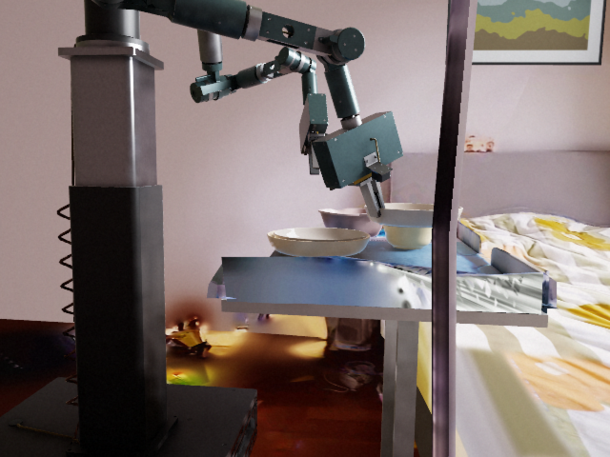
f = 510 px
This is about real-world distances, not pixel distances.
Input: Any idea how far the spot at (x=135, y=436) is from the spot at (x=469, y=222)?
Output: 1.615 m
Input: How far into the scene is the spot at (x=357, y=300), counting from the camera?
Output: 0.640 m
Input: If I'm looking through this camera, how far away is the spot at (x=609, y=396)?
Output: 0.797 m
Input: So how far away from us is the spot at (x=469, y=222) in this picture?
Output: 2.164 m
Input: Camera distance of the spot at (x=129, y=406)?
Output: 1.001 m
